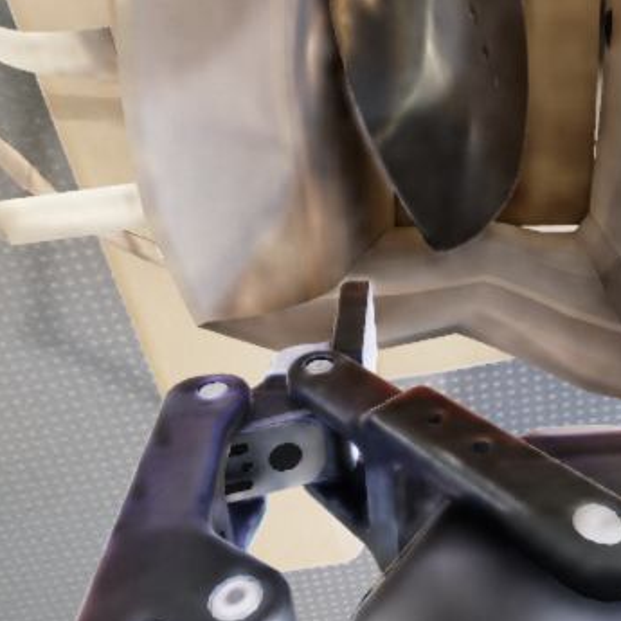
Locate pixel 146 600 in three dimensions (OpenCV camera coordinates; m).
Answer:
(-0.017, 0.031, 0.073)

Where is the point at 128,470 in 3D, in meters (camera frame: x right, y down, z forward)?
(-0.364, 0.328, 1.407)

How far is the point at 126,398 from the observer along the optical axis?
4.332 feet

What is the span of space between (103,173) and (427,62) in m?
0.188

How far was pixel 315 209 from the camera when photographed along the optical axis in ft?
1.201

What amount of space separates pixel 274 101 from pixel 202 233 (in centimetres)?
8.0

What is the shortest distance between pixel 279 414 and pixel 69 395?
130.5cm

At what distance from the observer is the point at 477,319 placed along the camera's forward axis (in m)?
0.264

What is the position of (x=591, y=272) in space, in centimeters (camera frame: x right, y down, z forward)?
(19.3, -2.6, 40.6)

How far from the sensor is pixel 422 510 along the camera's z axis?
0.324 ft

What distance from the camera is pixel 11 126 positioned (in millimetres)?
1087

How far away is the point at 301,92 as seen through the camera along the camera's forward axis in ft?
1.122

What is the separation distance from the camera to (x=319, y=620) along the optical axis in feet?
5.198

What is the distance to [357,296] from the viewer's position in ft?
0.470

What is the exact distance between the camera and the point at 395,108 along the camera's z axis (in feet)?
1.100

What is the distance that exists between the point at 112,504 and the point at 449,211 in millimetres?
1259
